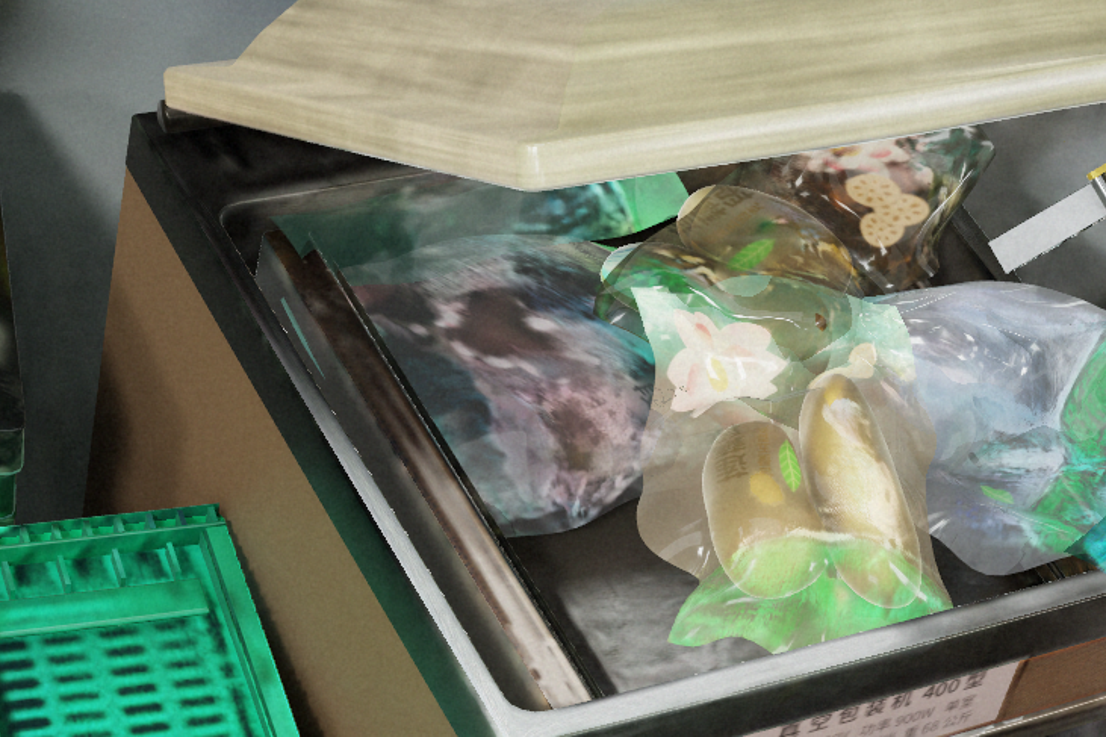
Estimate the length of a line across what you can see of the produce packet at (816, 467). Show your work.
Actual span ≈ 16.8 cm
Edges: (644, 472), (928, 464)
Apparent span = √((928 − 644)² + (472 − 464)²) = 284 px
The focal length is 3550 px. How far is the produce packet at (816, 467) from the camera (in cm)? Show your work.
Distance = focal length × actual span ÷ apparent span = 3550 × 16.8 ÷ 284 = 210.0 cm
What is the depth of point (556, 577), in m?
2.052
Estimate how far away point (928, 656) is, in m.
1.974
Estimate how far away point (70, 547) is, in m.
2.119
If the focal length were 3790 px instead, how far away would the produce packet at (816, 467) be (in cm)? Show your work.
Distance = focal length × actual span ÷ apparent span = 3790 × 16.8 ÷ 284 = 224.2 cm
